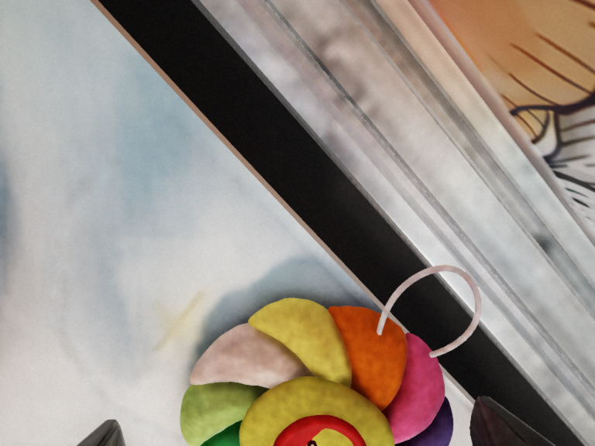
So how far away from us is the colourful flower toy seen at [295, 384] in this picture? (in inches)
3.5
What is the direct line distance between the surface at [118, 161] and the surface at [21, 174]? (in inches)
1.0
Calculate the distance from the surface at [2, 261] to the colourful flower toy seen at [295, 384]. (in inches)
3.5
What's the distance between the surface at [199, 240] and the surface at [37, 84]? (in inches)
2.2
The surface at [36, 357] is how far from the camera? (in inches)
4.1
